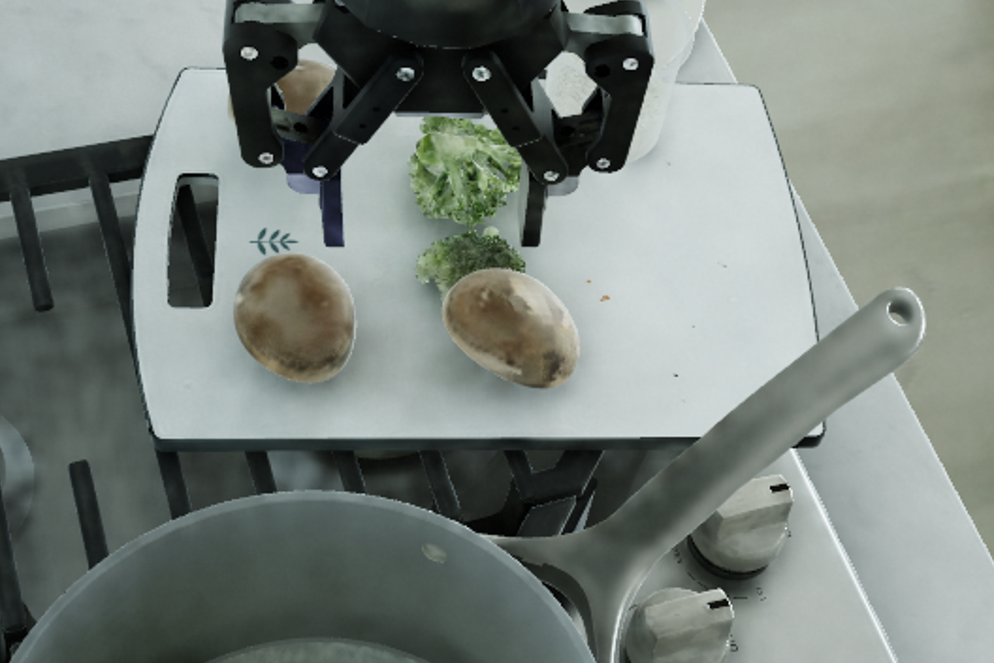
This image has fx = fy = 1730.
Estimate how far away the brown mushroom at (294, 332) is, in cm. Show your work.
Actual size ~ 5.4 cm
Edges: (294, 252), (294, 380)
Size in the image = 380 - 252 = 128 px
Depth = focal length * actual size / size in the image = 1730 * 5.4 / 128 = 73.0 cm
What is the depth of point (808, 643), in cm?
75.7
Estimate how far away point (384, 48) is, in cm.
56.5
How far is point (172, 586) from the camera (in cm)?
60.8
